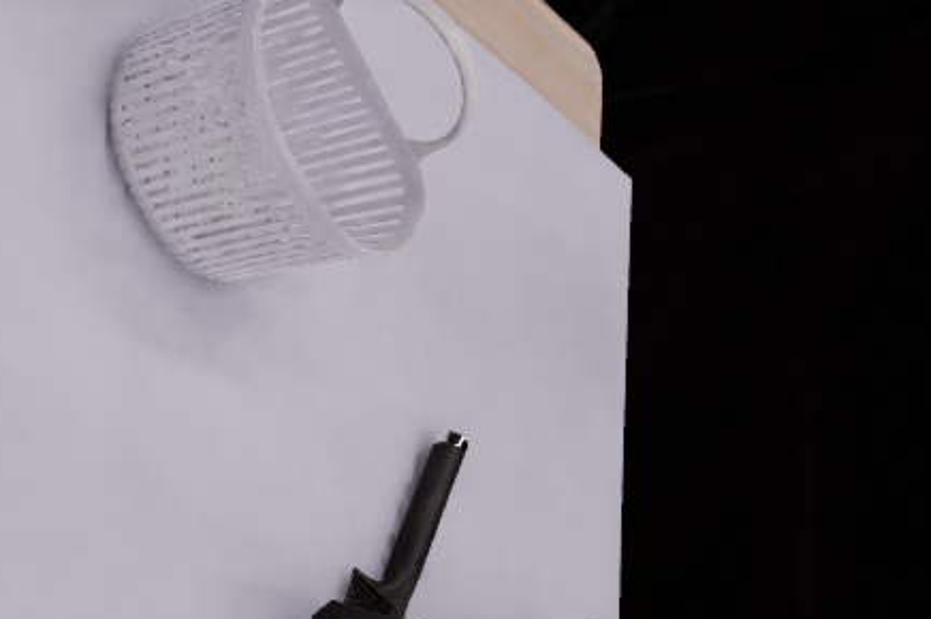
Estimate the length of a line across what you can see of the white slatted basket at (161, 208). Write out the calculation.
Actual size ≈ 15.9 cm
Edge pixels: (115, 140), (452, 140)
Size in pixels = 452 − 115 = 337 px
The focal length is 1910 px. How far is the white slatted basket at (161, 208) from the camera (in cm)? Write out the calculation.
Depth = focal length × actual size ÷ size in pixels = 1910 × 15.9 ÷ 337 = 90.1 cm
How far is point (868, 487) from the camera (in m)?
1.92
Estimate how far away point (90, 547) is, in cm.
83.5
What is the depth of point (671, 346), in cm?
211.6
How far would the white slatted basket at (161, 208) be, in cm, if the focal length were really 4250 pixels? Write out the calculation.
Depth = focal length × actual size ÷ size in pixels = 4250 × 15.9 ÷ 337 = 200.5 cm
